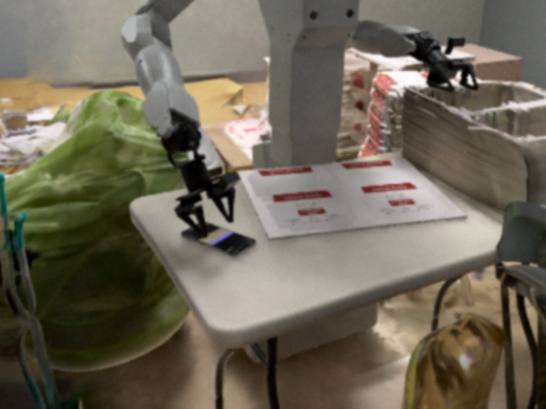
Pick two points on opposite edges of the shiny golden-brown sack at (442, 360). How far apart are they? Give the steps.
Actual size ≈ 18.1 cm
Opposite edges: (411, 356), (497, 369)
Size in the image = √((497 - 411)² + (369 - 356)²) = 87 px
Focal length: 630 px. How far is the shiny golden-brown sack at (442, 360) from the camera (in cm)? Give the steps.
Depth = focal length × actual size / size in the image = 630 × 18.1 / 87 = 131.1 cm
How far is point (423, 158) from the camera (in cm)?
185.1
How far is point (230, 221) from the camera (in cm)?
143.7
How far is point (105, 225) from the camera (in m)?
1.693
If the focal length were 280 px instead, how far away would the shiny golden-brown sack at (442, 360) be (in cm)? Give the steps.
Depth = focal length × actual size / size in the image = 280 × 18.1 / 87 = 58.3 cm
